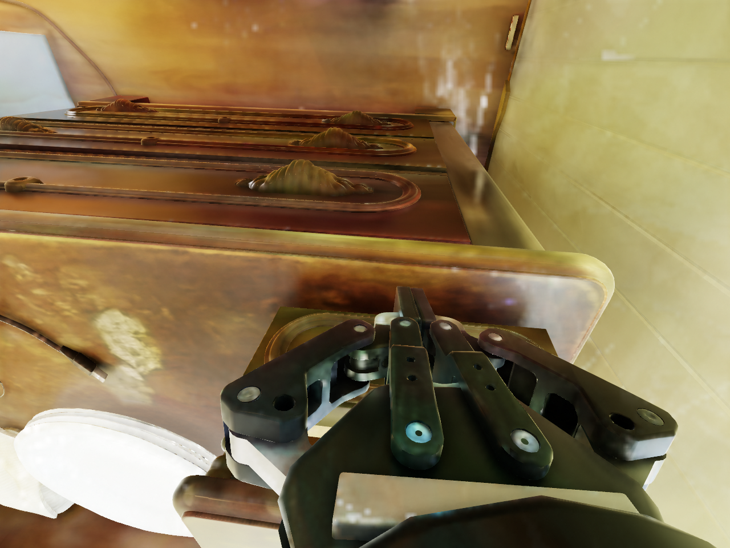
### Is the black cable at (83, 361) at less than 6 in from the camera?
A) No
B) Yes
A

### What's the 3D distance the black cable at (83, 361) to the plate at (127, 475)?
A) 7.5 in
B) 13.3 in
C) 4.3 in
A

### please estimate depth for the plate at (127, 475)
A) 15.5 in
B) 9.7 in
A

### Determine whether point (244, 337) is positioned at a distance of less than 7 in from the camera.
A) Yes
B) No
B

